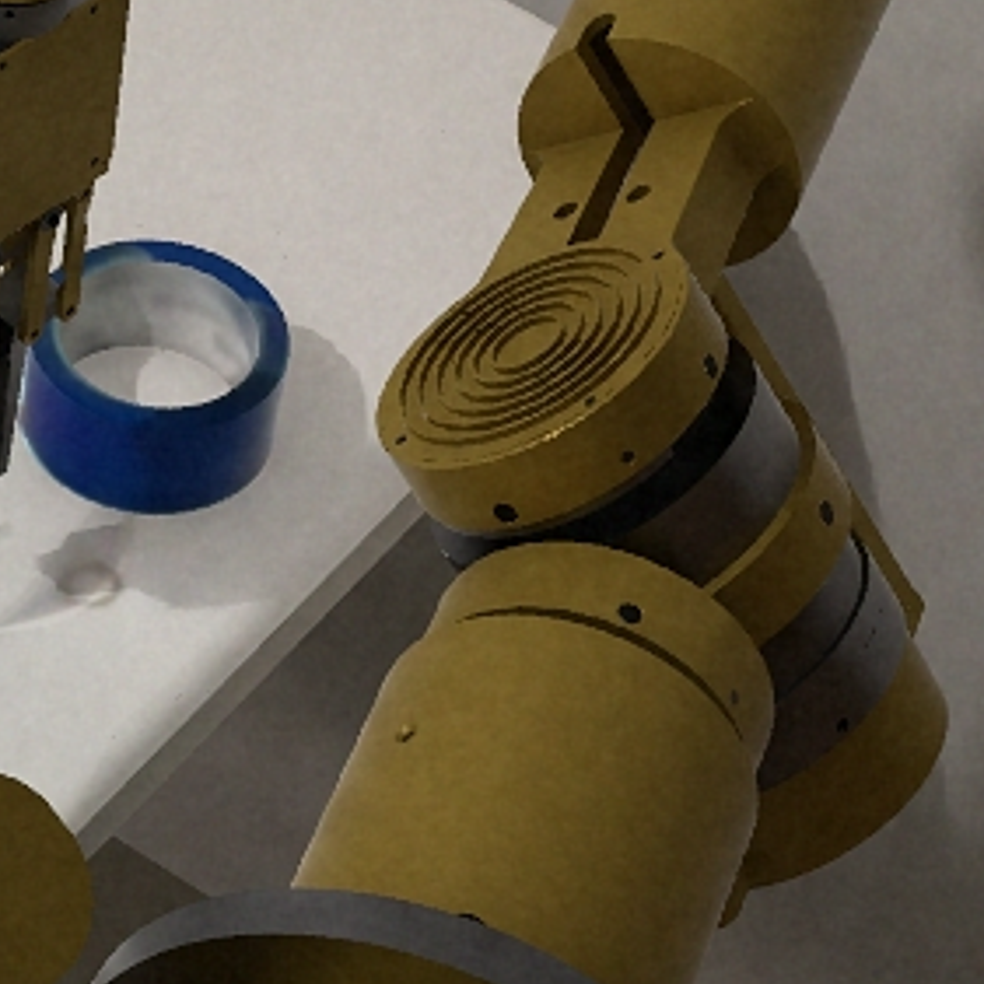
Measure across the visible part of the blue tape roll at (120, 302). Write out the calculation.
True size ≈ 11.4 cm
Edges: (129, 511), (178, 241)
Apparent size = √((178 − 129)² + (511 − 241)²) = 274 px
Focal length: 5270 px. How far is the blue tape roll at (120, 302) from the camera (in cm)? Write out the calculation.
Distance from the camera = focal length × true size ÷ apparent size = 5270 × 11.4 ÷ 274 = 219.3 cm
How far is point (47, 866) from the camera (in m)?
0.987
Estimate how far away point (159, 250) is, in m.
2.091
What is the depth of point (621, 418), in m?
1.352
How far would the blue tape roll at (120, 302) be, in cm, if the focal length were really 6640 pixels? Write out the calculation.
Distance from the camera = focal length × true size ÷ apparent size = 6640 × 11.4 ÷ 274 = 276.3 cm
